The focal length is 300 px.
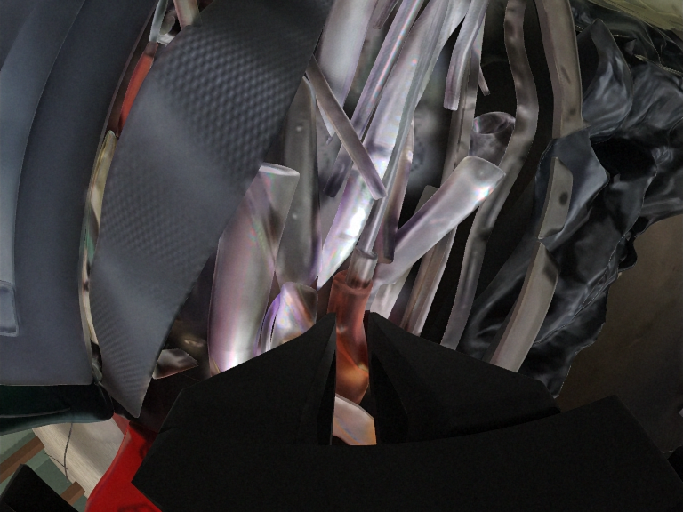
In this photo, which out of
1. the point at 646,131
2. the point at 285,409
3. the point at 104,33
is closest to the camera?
the point at 285,409

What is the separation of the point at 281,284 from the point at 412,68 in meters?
0.096

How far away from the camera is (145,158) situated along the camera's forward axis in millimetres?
65

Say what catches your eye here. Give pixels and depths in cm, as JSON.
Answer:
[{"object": "long thin metal strip", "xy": [340, 127], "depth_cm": 10.1}, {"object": "shiny silvery strip", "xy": [379, 154], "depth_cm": 10.2}]

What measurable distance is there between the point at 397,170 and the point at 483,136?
0.116 feet

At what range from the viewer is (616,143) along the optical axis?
0.099 meters

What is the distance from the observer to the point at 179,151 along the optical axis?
67 millimetres

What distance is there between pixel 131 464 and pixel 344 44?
25.4cm

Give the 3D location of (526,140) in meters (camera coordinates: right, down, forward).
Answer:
(0.066, -0.041, 0.087)

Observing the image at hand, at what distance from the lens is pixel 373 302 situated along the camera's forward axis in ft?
0.455

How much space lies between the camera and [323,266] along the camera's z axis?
119mm

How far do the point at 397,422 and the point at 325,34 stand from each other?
148 mm

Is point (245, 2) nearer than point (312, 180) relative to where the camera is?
Yes

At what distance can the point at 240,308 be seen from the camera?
10.8cm

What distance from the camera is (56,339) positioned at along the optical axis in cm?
8.6

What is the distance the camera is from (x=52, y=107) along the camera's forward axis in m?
0.060

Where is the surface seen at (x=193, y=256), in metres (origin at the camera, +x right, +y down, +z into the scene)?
(-0.044, 0.000, 0.082)

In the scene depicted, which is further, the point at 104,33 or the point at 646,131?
the point at 646,131
